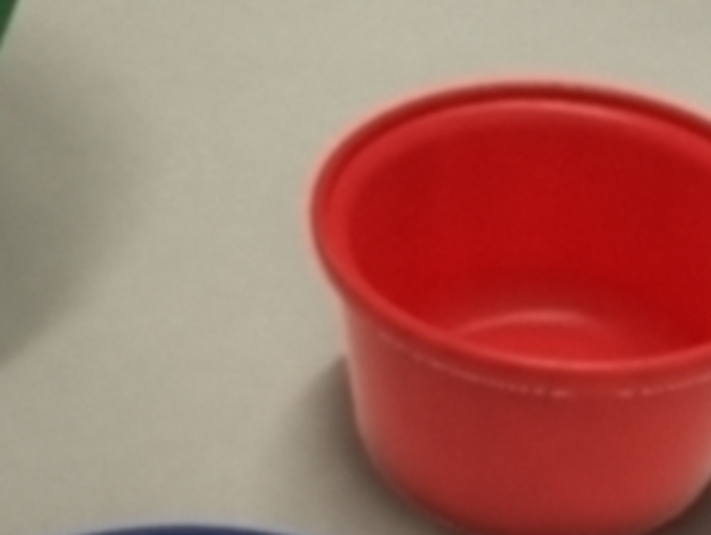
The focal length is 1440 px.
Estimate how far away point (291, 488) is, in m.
0.21
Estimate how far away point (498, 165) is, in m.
0.23
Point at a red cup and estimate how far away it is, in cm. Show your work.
Position in the image: (589, 285)
Endpoints: (525, 79), (639, 534)
Apparent size = √((639 − 525)² + (534 − 79)²) = 469 px
Actual size ≈ 7.4 cm
Depth = focal length × actual size / apparent size = 1440 × 7.4 / 469 = 22.7 cm
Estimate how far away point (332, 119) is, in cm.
28.8
